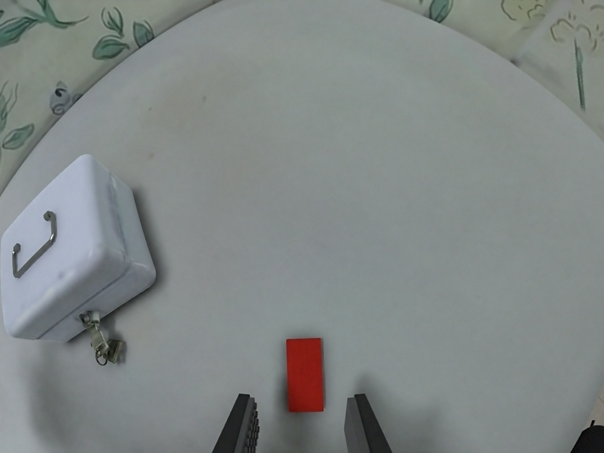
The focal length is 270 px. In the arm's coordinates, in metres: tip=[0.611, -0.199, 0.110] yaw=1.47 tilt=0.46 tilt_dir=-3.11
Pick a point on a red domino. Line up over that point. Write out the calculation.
Red domino: pixel (309, 354)
Spot straight below the gripper: (306, 396)
Error right in the image ≈ 0.002 m
Error up in the image ≈ 0.023 m
Image right, in the arm's axes = (cos(yaw), sin(yaw)) = (cos(1.47), sin(1.47)) = (0.101, 0.995)
Image up, in the arm's axes = (-sin(yaw), cos(yaw)) = (-0.995, 0.101)
Move = error right · image right + error up · image up = 0.002 · (0.101, 0.995) + 0.023 · (-0.995, 0.101) = (-0.023, 0.004) m
Target = tip + move = (0.611, -0.199) + (-0.023, 0.004) = (0.588, -0.195) m
Distance to move = √((-0.023)² + 0.004²) = 0.023 m
Lined up before the move (within 0.02 m)? 0.023 ≥ 0.02, so no
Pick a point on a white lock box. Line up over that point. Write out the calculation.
White lock box: pixel (74, 235)
Spot straight below the gripper: (306, 396)
Error right in the image ≈ -0.122 m
Error up in the image ≈ 0.074 m
Image right, in the arm's axes = (cos(yaw), sin(yaw)) = (cos(1.47), sin(1.47)) = (0.101, 0.995)
Image up, in the arm's axes = (-sin(yaw), cos(yaw)) = (-0.995, 0.101)
Move = error right · image right + error up · image up = -0.122 · (0.101, 0.995) + 0.074 · (-0.995, 0.101) = (-0.086, -0.114) m
Target = tip + move = (0.611, -0.199) + (-0.086, -0.114) = (0.525, -0.313) m
Distance to move = √((-0.086)² + (-0.114)²) = 0.143 m
Lined up before the move (within 0.02 m)? 0.143 ≥ 0.02, so no
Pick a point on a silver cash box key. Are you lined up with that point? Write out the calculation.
Silver cash box key: pixel (96, 337)
Spot straight below the gripper: (306, 396)
Error right in the image ≈ -0.138 m
Error up in the image ≈ 0.019 m
Image right, in the arm's axes = (cos(yaw), sin(yaw)) = (cos(1.47), sin(1.47)) = (0.101, 0.995)
Image up, in the arm's axes = (-sin(yaw), cos(yaw)) = (-0.995, 0.101)
Move = error right · image right + error up · image up = -0.138 · (0.101, 0.995) + 0.019 · (-0.995, 0.101) = (-0.033, -0.135) m
Target = tip + move = (0.611, -0.199) + (-0.033, -0.135) = (0.578, -0.334) m
Distance to move = √((-0.033)² + (-0.135)²) = 0.139 m
Lined up (within 0.02 m)? 0.139 ≥ 0.02, so no
